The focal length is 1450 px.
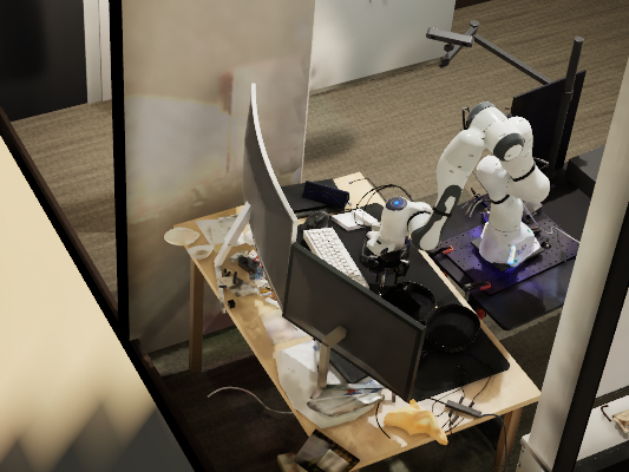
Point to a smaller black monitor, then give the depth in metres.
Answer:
[347, 326], 4.429 metres

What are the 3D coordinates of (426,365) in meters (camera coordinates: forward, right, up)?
(4.714, 0.365, -0.421)

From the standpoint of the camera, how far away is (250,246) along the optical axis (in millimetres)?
5085

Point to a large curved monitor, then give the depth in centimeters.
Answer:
[267, 225], 463.2 centimeters

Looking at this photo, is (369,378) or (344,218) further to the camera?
(344,218)

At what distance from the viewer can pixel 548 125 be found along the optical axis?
535.3 centimetres

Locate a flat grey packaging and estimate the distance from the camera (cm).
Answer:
(335, 412), 449.8 cm

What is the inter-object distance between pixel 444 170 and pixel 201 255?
92.5cm

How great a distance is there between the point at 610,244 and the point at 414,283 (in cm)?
123.6

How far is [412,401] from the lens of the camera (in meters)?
4.585

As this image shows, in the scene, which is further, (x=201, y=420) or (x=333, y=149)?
(x=333, y=149)

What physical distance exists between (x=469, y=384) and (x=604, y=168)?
46.00 inches

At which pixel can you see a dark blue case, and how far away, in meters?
(326, 197), 5.222 meters

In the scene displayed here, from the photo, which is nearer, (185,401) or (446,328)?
(446,328)

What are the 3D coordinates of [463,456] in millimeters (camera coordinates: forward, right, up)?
(5417, 556, -823)

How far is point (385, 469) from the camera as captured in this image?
5.345 metres

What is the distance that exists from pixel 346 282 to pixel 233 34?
102.2 centimetres

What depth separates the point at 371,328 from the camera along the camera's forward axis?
435.9 cm

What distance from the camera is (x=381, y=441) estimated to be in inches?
175.78

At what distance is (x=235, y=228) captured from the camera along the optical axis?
4.862m

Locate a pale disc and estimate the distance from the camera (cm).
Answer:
[177, 235], 509.0 cm

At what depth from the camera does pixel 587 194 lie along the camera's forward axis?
17.931 feet
